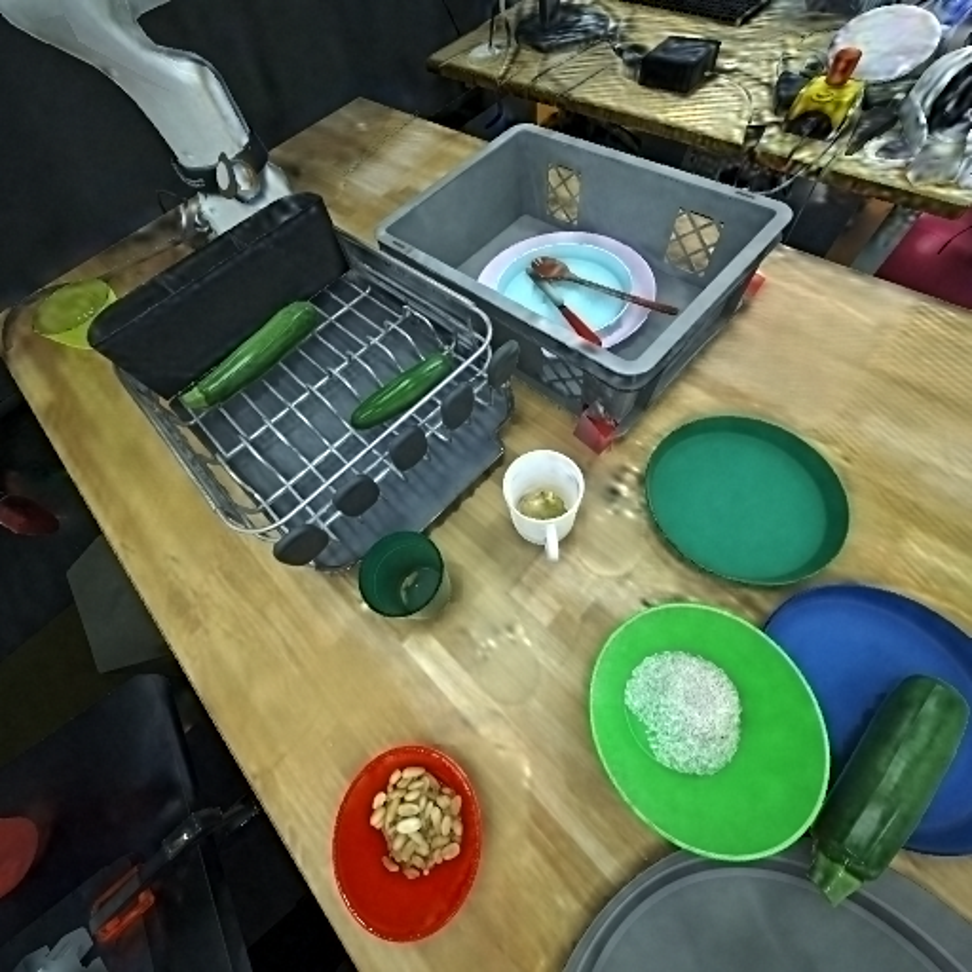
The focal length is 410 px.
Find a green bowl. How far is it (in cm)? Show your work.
Position in the image: (783, 803)
Edge pixels: (632, 809), (786, 655)
Span in the image = √((786 − 632)² + (809 − 655)²) = 218 px
Real span ≈ 15.8 cm
Distance from the camera = focal length × real span / span in the image = 410 × 15.8 / 218 = 29.7 cm
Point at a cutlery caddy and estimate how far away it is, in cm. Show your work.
Position in the image: (236, 306)
Edge pixels: (119, 366), (330, 216)
Span in the image = √((330 − 119)² + (366 − 216)²) = 259 px
Real span ≈ 29.9 cm
Distance from the camera = focal length × real span / span in the image = 410 × 29.9 / 259 = 47.3 cm
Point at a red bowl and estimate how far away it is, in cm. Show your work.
Position in the image: (435, 902)
Edge pixels: (332, 844), (480, 844)
Span in the image = 480 − 332 = 148 px
Real span ≈ 10.9 cm
Distance from the camera = focal length × real span / span in the image = 410 × 10.9 / 148 = 30.2 cm
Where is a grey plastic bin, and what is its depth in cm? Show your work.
Position in the image: (454, 253)
Edge pixels: (490, 143), (706, 343)
Span in the image = √((706 − 490)² + (343 − 143)²) = 294 px
Real span ≈ 40.6 cm
Distance from the camera = focal length × real span / span in the image = 410 × 40.6 / 294 = 56.6 cm
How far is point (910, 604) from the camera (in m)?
0.348
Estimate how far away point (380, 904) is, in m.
0.294
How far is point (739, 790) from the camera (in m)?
0.303
